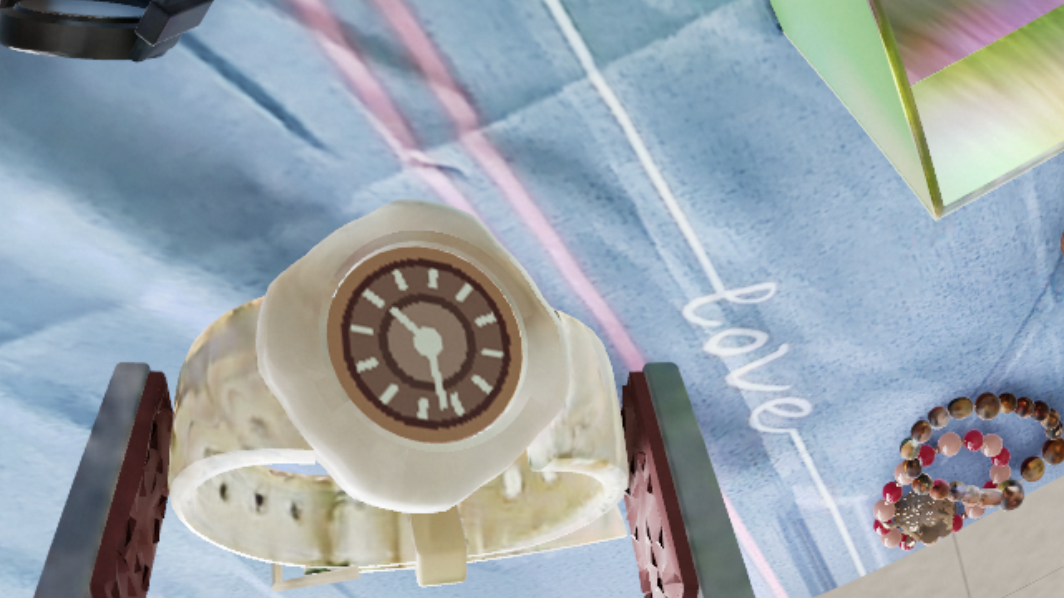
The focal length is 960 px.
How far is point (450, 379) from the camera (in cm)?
12.0
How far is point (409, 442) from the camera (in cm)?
11.3
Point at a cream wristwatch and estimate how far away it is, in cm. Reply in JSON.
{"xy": [351, 379], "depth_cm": 11.6}
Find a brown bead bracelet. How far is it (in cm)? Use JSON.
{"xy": [1053, 427], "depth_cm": 27.9}
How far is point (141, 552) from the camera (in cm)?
12.0
